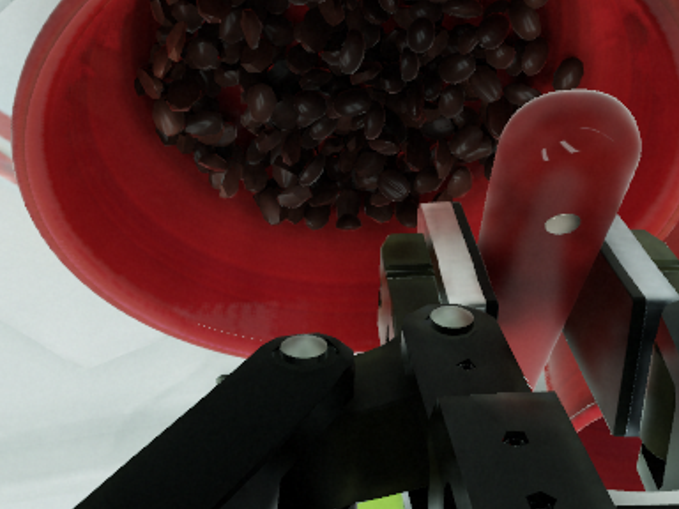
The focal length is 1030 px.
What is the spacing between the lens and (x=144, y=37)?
0.272 meters

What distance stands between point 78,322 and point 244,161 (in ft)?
0.376

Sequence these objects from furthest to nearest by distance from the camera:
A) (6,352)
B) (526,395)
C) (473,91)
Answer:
(6,352) > (473,91) > (526,395)

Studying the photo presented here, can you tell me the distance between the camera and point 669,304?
0.421 ft

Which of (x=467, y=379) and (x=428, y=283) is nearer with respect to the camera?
(x=467, y=379)

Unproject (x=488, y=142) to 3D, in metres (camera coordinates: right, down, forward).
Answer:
(0.043, -0.032, 0.296)

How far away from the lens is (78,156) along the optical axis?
10.14 inches

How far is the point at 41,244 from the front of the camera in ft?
1.138

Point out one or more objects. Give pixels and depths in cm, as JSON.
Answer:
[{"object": "knife", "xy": [545, 177], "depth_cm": 12.6}]

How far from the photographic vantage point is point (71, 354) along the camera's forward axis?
398 mm

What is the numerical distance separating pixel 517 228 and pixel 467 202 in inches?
7.04

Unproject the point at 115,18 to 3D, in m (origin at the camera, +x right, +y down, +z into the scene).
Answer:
(-0.054, -0.056, 0.248)

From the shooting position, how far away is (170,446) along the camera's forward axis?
0.339 feet

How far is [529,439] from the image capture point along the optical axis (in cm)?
9.5

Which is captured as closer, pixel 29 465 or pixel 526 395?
pixel 526 395

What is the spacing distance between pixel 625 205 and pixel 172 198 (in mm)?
125

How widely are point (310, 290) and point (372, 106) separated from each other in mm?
64

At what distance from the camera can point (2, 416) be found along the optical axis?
44.2 cm
